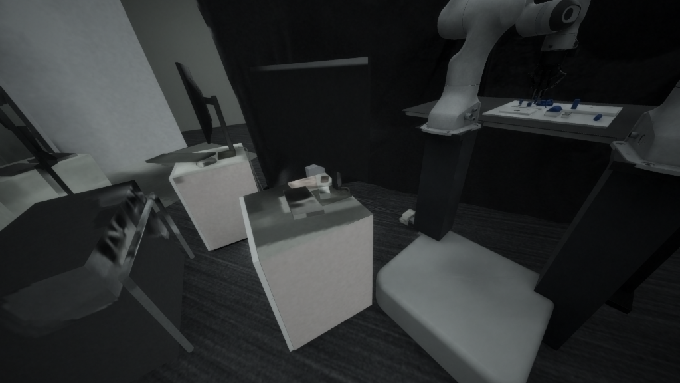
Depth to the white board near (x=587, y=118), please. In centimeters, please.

79.7 centimeters.

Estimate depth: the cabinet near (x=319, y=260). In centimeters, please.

68.8 centimeters.

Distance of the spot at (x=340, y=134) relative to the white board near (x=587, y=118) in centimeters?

95.4 centimeters.

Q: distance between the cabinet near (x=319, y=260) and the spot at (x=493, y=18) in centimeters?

86.2 centimeters.

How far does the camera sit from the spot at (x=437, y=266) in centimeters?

90.0 centimeters.

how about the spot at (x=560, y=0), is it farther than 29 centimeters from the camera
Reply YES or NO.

YES.

